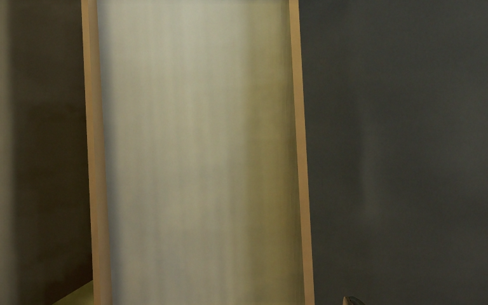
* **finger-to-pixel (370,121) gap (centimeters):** 35.5
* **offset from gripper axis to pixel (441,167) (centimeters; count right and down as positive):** (24.9, 5.4)
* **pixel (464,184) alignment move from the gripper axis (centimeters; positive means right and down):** (27.5, 7.3)
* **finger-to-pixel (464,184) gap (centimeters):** 39.8
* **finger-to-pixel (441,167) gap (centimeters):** 38.6
